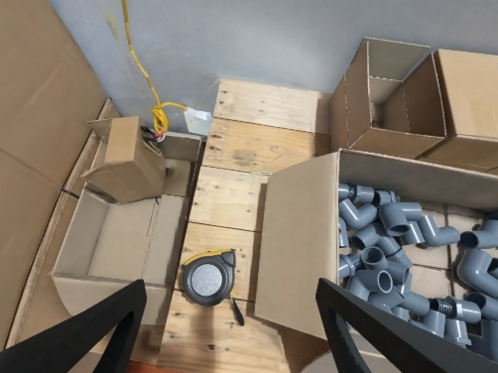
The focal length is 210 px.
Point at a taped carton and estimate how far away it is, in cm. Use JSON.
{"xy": [480, 119], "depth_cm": 27.2}
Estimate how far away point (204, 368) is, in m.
0.27
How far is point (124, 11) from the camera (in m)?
0.30
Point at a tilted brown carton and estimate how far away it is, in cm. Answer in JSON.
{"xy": [125, 177], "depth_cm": 41.9}
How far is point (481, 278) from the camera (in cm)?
28.0
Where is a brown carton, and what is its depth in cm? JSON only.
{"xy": [358, 124], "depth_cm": 29.1}
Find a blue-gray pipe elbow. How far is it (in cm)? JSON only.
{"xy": [374, 283], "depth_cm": 25.8}
